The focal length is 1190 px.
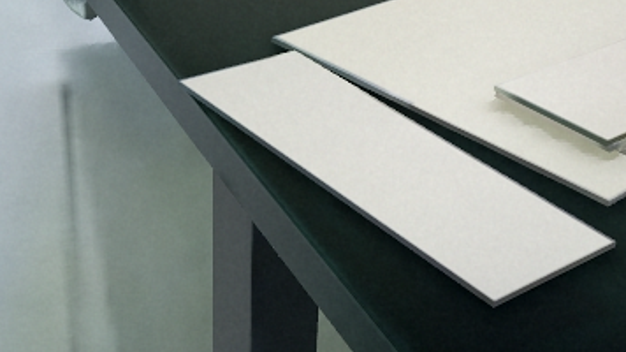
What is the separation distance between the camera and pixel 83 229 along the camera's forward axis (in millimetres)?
659

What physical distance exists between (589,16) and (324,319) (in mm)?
332

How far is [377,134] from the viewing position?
0.398 metres

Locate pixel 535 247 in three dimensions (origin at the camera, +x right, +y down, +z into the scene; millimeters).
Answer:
(64, 21, 342)

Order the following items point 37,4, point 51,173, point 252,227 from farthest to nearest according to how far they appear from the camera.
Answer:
point 51,173
point 37,4
point 252,227

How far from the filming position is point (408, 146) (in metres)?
0.391

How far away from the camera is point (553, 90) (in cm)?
41.4

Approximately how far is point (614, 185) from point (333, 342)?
0.428 metres

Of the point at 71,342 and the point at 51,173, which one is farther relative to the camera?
the point at 71,342

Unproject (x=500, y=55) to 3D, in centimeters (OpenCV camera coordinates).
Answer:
(7.3, -4.7, 45.9)

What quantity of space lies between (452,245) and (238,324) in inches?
9.19

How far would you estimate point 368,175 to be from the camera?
0.374 metres

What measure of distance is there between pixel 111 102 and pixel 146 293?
127mm

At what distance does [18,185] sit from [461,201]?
333 millimetres

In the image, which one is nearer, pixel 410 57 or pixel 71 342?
pixel 410 57

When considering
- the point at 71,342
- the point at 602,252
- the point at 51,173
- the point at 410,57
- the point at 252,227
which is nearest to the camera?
the point at 602,252

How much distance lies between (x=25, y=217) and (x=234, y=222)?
0.517 ft

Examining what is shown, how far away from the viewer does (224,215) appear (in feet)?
1.796

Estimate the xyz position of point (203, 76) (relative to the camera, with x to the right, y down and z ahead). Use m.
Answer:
(-0.040, -0.036, 0.432)

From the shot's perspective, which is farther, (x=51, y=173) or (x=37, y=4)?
(x=51, y=173)

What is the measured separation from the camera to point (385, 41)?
467mm

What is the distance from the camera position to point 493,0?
20.07 inches

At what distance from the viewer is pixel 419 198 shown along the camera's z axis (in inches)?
14.31
